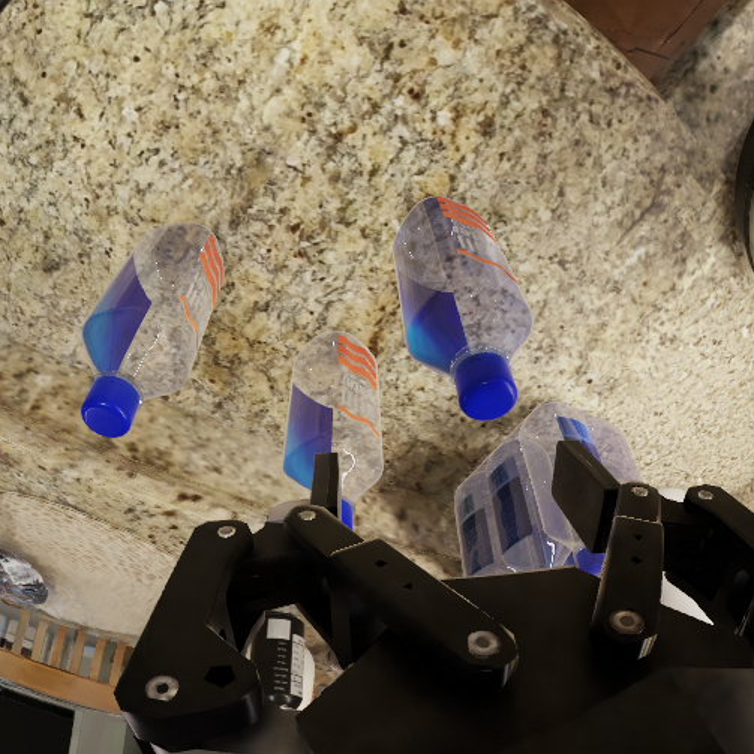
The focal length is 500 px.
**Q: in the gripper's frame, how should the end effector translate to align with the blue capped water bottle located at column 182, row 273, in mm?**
left 135; up 60

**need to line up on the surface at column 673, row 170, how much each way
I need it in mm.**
right 223; up 150

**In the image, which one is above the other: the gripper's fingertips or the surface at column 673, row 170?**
the surface at column 673, row 170

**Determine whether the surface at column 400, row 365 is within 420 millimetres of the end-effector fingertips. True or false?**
true

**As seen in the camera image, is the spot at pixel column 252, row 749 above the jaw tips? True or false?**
false

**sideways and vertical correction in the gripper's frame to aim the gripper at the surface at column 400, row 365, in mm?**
right 17; down 34

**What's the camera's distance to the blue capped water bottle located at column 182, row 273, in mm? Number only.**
293

